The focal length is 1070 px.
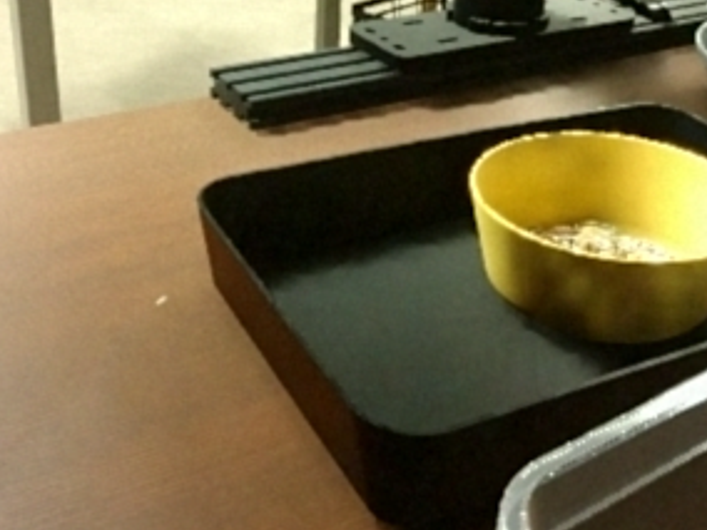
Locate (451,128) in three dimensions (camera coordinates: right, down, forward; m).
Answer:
(0.058, -0.081, 0.626)

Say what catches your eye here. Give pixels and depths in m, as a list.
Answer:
- yellow bowl (563,277): 0.410 m

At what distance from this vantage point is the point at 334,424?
1.158 ft

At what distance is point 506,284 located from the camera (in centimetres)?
43.9

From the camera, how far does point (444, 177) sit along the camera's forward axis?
51.1 centimetres

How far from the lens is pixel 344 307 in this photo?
0.45 m

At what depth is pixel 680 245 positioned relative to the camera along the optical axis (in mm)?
487

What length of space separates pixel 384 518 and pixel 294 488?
3.5cm

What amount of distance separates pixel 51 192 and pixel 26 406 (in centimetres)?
17.0

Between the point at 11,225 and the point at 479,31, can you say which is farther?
the point at 479,31

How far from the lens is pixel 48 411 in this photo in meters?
0.39

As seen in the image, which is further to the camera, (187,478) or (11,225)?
(11,225)

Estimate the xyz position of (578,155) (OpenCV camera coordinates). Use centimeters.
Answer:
(10.6, -5.2, 49.8)

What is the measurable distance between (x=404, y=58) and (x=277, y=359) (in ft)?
0.96

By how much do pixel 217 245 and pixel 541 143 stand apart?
16.4 centimetres

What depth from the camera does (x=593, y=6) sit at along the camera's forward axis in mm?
741

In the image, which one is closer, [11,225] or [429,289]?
[429,289]

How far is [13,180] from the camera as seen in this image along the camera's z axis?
0.55m
